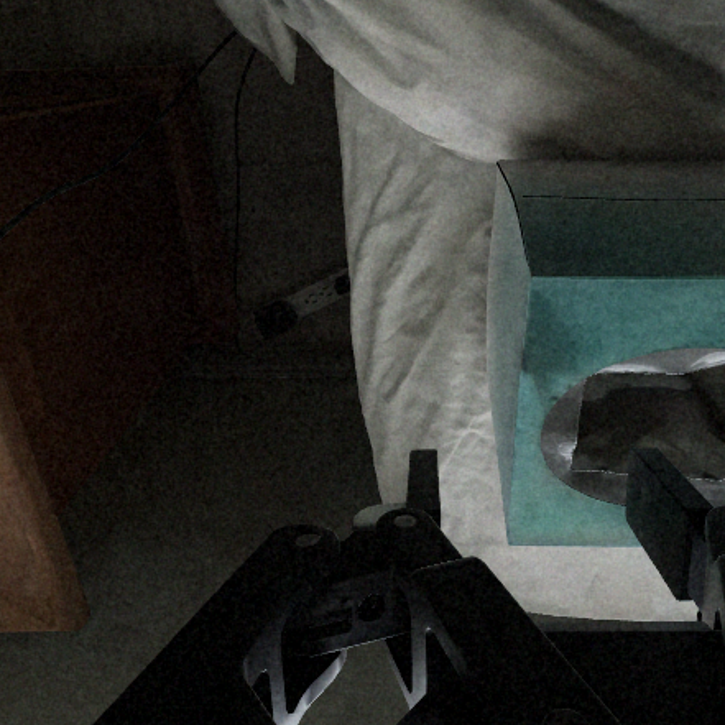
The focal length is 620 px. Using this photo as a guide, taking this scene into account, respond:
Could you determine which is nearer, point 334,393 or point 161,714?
point 161,714

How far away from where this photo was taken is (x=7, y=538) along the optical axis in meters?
0.482

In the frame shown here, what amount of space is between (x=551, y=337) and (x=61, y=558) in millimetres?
466

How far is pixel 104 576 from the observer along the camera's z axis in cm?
67.3

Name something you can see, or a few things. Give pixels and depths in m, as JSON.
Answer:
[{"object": "teal tissue box", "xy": [674, 275], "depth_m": 0.168}, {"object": "power strip", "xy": [331, 286], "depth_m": 1.017}]

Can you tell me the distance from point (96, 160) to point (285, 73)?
10.84 inches

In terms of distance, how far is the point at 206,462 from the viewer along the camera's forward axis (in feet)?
2.761

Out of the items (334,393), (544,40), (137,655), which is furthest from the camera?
(334,393)

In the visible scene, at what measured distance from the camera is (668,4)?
0.239m

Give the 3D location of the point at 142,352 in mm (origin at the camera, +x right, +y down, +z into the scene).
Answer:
(-257, -12, 759)

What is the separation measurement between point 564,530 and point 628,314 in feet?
0.299

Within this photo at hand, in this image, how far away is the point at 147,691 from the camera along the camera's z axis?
0.081 m

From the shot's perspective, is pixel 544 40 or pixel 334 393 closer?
pixel 544 40

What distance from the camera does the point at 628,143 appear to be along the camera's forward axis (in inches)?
10.49

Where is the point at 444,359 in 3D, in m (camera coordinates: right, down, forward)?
(0.050, -0.002, 0.356)

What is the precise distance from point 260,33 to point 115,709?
1.643 ft

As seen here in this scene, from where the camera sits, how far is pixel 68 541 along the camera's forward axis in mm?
723

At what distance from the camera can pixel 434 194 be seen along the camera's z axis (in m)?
0.333
